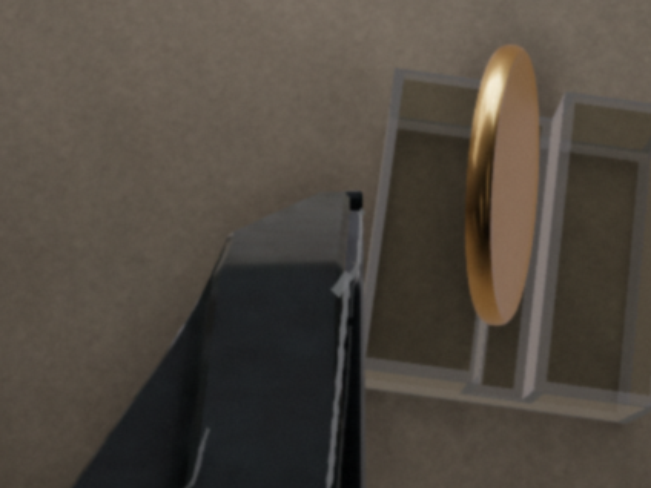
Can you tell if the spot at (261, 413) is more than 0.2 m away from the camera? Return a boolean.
false

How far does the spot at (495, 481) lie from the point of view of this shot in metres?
0.13

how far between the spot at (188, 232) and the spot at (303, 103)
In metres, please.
0.02

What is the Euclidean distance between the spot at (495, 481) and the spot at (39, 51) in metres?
0.07

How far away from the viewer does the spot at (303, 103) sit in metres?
0.14

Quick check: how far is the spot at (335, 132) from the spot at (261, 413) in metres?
0.08

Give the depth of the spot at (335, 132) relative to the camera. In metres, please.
0.14

